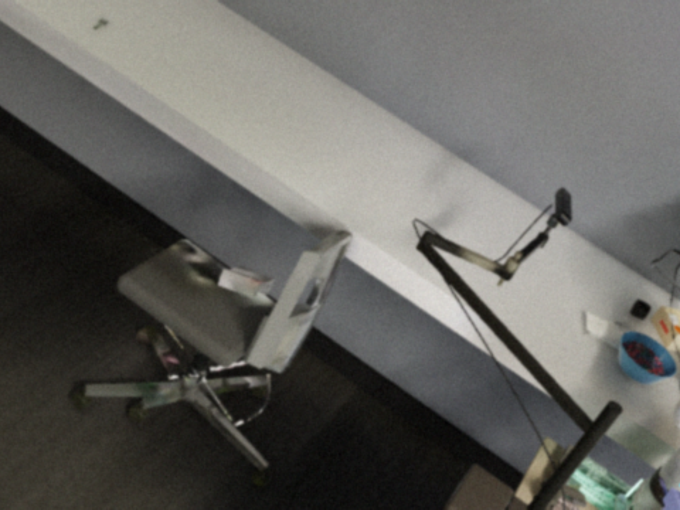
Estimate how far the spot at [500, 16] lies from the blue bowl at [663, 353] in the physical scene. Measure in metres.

1.17

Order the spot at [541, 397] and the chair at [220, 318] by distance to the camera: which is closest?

chair at [220, 318]

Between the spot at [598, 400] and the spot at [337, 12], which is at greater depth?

spot at [337, 12]

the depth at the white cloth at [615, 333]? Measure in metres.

2.99

